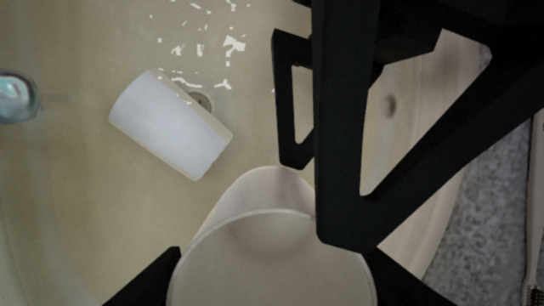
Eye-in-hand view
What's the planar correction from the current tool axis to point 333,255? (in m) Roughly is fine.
To line the gripper up with point 333,255 in its own frame, it should move 0.03 m to the right and 0.02 m down.
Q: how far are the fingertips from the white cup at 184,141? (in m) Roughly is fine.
From the fingertips, the distance to the white cup at 184,141 comes to 0.17 m.
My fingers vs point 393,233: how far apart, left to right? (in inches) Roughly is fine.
The lateral offset of point 393,233 from the gripper fingertips is 4 in to the right.
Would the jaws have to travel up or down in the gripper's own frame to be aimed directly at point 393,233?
In the gripper frame, the vertical direction toward point 393,233 is down.
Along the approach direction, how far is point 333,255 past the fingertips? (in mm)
Along where the gripper points, the separation between its tips and point 333,255 is 21 mm.
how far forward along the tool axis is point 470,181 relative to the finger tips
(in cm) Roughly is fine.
Looking down the gripper's axis, the fingertips are behind point 470,181 by 12 cm.
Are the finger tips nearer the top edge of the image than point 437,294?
Yes.
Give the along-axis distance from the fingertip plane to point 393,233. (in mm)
Along where the gripper points, the separation between its tips and point 393,233 is 108 mm.
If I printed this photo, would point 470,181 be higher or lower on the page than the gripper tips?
In the photo, point 470,181 appears higher than the gripper tips.
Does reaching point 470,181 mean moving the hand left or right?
Compared with the jaws, point 470,181 is off to the right.
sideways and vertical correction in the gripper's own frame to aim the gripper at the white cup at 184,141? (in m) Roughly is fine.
The in-plane displacement from the gripper axis to the white cup at 184,141 amounts to 0.07 m to the left and 0.03 m down.
